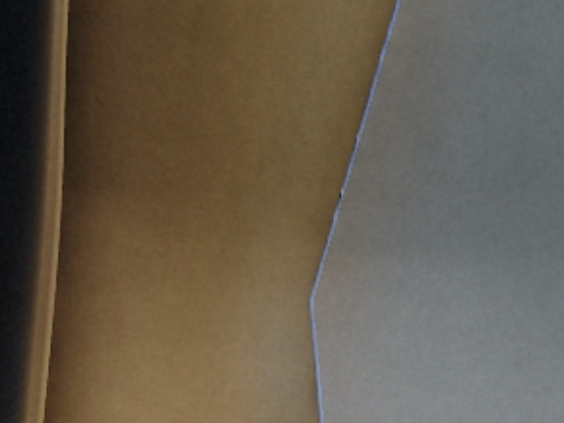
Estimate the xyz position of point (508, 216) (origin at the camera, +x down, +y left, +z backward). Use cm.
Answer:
(0.1, -2.5, -16.1)

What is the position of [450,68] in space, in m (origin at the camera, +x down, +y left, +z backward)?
(-0.016, -0.019, -0.163)

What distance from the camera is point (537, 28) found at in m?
0.164

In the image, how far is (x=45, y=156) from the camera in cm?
14.4

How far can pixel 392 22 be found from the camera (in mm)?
164

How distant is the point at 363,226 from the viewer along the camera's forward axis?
0.527ft

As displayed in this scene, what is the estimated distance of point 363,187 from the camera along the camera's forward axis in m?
0.161

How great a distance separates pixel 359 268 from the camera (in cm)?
16.0

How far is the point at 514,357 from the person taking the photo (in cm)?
15.9

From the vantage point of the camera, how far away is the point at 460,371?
6.26 inches

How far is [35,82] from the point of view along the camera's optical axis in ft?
0.463
